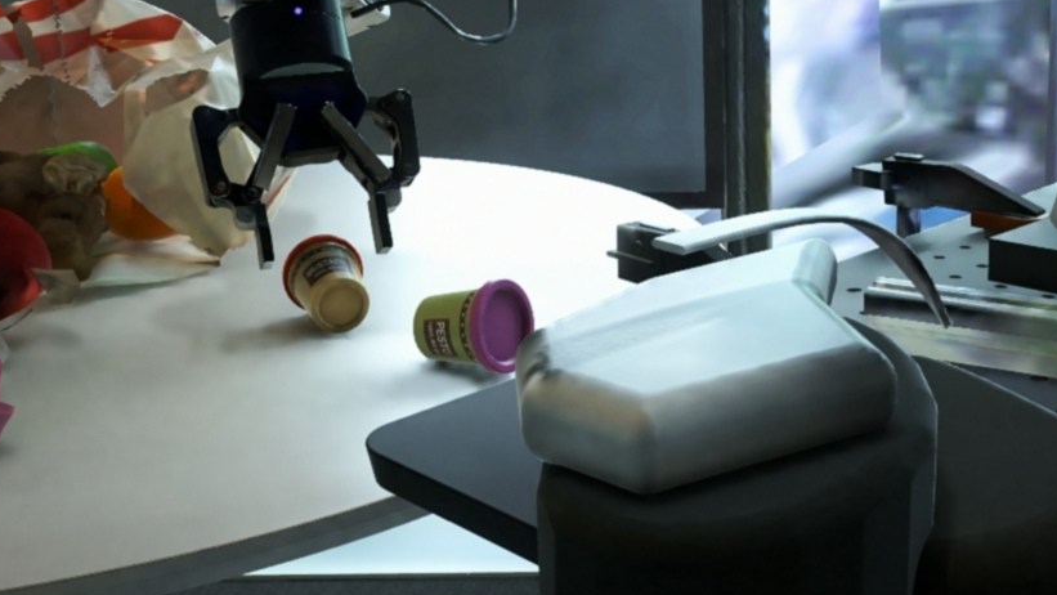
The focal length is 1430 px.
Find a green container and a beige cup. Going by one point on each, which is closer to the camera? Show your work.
Green container: pixel (435, 335), depth ≈ 80.0 cm
Beige cup: pixel (332, 268), depth ≈ 88.2 cm
Compare the depths: 80.0 < 88.2
Answer: green container
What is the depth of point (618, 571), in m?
0.322
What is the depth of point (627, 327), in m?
0.389
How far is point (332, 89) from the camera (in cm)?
92.3
